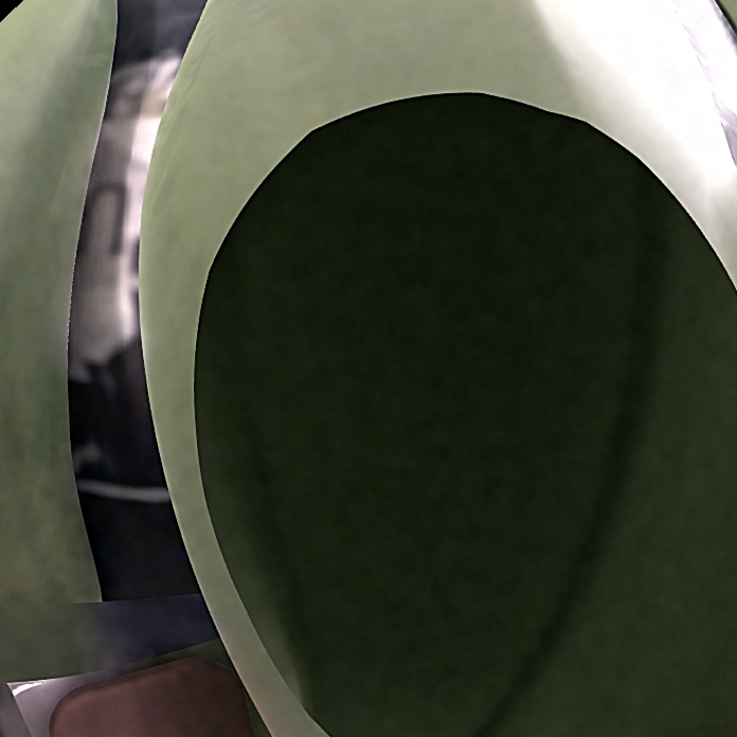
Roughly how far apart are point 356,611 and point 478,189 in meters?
0.079

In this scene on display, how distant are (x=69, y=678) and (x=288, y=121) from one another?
0.187ft

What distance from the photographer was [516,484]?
65mm

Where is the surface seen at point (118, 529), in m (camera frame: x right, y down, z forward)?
(-0.076, 0.046, 0.089)

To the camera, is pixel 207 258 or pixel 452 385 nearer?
pixel 207 258

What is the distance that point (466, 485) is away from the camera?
0.064m

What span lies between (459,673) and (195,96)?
11.3 cm

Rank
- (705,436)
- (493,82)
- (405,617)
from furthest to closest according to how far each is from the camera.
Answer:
(405,617) > (705,436) > (493,82)

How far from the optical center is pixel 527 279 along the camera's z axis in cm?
6.1

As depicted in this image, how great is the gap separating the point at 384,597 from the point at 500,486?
0.102 ft

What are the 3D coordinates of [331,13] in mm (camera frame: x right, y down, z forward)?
(-3, -22, 16)

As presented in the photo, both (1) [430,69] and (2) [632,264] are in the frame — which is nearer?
(1) [430,69]

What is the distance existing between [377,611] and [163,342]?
67 mm

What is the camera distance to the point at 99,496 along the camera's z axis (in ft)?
0.283

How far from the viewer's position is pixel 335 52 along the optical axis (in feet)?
0.050

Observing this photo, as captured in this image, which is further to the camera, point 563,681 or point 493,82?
point 563,681

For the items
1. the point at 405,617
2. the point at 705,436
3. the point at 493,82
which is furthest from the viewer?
the point at 405,617

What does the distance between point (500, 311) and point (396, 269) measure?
0.019m

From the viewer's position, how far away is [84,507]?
85mm

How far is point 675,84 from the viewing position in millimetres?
16

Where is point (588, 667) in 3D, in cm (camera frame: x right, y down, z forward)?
(5.1, 6.9, 5.7)

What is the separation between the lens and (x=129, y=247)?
0.081m

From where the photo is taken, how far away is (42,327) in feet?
0.203
